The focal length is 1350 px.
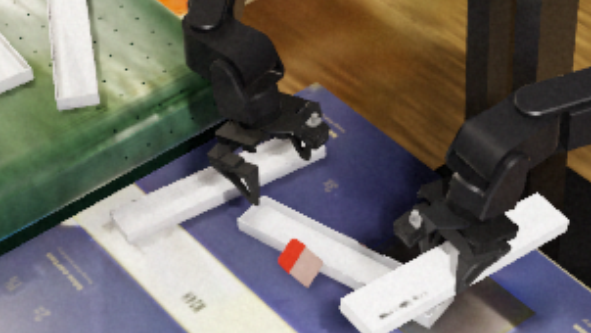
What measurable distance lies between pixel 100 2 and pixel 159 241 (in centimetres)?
40.5

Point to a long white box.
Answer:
(394,292)

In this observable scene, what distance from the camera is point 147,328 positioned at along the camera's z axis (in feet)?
5.435

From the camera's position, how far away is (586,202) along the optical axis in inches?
94.00

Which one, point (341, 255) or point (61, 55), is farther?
point (61, 55)

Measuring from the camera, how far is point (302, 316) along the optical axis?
5.421 ft

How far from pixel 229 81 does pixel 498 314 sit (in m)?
0.430

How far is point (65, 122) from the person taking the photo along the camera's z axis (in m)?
1.774

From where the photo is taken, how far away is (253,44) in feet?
5.170

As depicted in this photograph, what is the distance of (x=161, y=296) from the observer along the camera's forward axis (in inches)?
66.64

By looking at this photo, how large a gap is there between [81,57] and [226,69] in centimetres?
37.8

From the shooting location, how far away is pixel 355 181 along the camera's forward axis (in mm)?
1822

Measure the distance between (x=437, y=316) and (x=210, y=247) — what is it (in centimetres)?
31.5

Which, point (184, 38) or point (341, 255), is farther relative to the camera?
point (341, 255)

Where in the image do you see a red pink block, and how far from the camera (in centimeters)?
(302, 255), 169.6 centimeters

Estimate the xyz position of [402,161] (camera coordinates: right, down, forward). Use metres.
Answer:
(0.146, -0.007, 1.844)

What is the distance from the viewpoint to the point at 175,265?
5.678 feet

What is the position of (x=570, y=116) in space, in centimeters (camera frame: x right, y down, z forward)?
(28.7, -5.2, 139.5)
